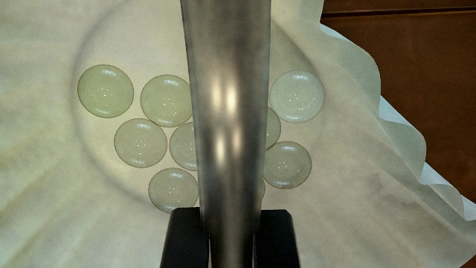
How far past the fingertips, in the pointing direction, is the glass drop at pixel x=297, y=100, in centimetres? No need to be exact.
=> The glass drop at pixel x=297, y=100 is 8 cm ahead.
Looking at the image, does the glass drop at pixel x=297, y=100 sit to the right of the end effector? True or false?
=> true
